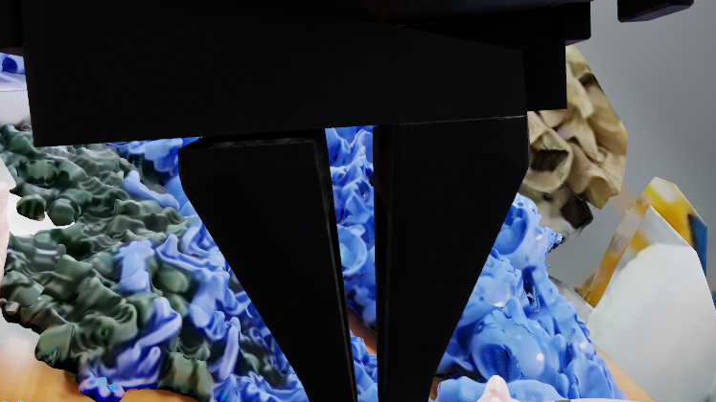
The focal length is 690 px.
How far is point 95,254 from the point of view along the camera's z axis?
36.5cm

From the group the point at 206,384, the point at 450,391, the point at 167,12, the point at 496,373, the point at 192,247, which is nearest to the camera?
the point at 167,12

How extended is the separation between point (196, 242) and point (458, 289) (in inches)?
13.08

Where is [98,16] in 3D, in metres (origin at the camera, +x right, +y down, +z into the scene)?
(-0.035, -0.025, 0.094)

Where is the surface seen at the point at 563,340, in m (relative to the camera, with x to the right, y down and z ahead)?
(0.146, 0.100, 0.494)

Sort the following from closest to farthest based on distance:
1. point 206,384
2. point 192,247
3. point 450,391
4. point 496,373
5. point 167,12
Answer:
point 167,12
point 206,384
point 192,247
point 450,391
point 496,373

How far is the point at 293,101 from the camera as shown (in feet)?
0.32

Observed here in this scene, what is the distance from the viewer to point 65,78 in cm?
9.4

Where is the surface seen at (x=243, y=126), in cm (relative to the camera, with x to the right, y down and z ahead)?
(-1.6, -1.0, 9.6)

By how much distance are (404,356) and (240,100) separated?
0.05 metres

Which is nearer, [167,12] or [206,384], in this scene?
[167,12]

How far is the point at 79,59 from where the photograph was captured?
0.09m

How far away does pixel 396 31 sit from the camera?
99 millimetres

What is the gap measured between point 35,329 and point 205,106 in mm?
262

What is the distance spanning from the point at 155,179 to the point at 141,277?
22.6cm

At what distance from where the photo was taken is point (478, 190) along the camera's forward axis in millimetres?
100

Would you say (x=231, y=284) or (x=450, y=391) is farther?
(x=450, y=391)

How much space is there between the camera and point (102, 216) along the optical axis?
0.43 m

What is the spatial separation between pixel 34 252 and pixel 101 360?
0.264 feet

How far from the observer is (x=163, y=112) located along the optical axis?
96mm

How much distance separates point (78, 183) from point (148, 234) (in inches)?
2.89

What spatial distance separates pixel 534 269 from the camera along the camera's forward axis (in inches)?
22.50

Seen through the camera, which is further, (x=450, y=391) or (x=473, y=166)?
(x=450, y=391)
